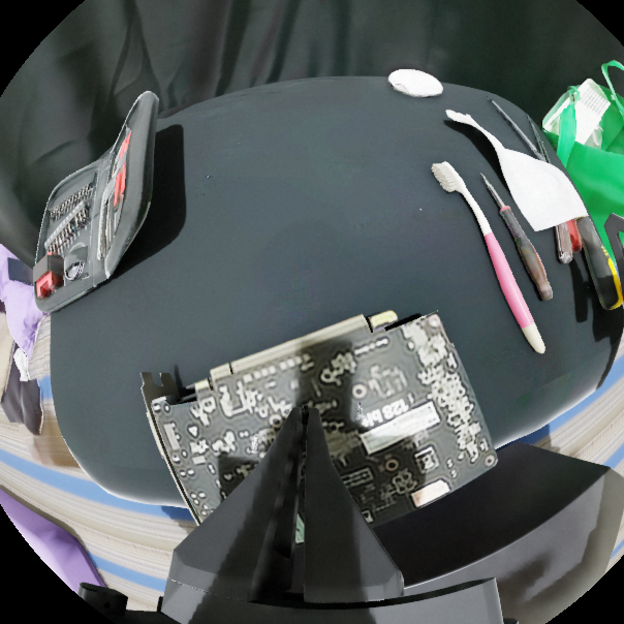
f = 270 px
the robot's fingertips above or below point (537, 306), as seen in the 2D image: below
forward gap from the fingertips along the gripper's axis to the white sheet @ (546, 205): 136 millimetres
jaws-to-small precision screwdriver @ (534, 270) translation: right by 171 millimetres / up by 32 millimetres / forward by 90 millimetres
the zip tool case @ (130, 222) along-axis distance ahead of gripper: 74 millimetres
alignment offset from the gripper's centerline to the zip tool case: left by 119 millimetres / up by 72 millimetres
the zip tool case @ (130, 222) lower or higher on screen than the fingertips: higher
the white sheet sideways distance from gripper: right by 213 millimetres
